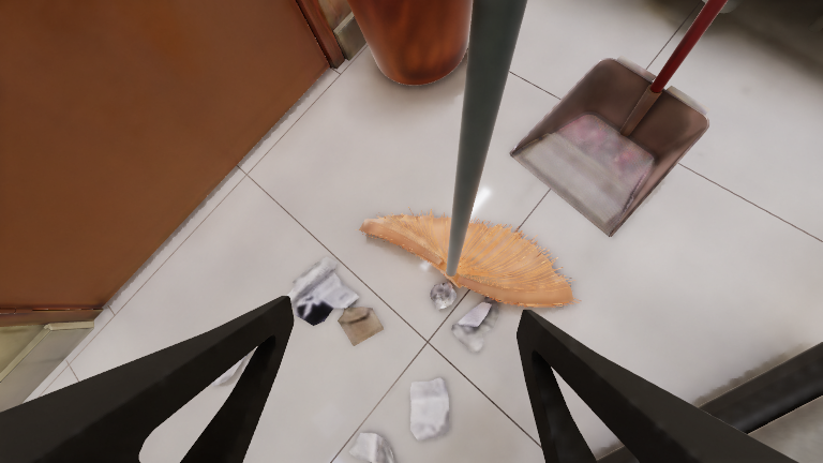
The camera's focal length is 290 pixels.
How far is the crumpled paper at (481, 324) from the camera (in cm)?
56.2
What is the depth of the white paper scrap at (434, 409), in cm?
53.4
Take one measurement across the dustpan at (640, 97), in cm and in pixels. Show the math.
Physical span ≈ 21.3 cm
Edge pixels: (599, 60), (693, 145)
Apparent span = sqrt((693 - 599)^2 + (145 - 60)^2) = 127 px
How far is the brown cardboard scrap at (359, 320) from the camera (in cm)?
61.3
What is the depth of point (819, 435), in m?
0.319
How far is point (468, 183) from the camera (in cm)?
19.8
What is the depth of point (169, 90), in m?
0.531
